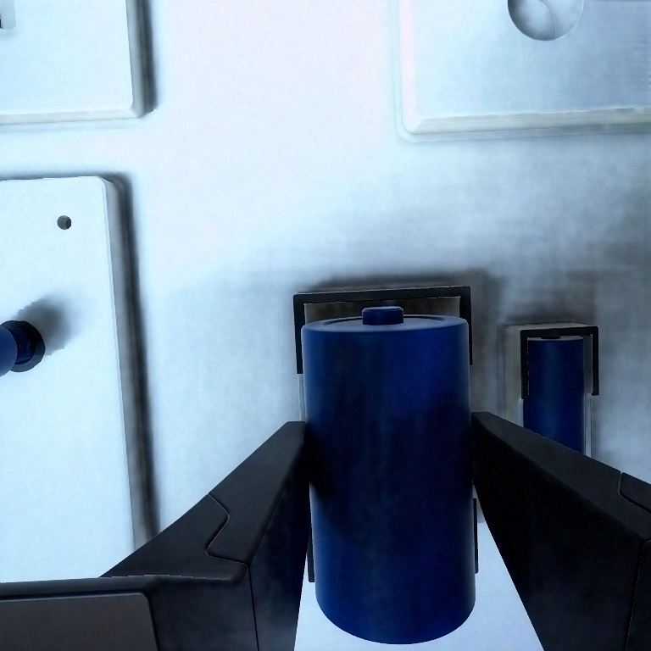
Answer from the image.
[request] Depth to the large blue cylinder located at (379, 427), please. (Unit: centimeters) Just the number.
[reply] 9.0
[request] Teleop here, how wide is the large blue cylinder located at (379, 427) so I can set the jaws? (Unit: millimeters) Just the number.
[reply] 31
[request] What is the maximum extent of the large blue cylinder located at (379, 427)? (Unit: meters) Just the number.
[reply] 0.061
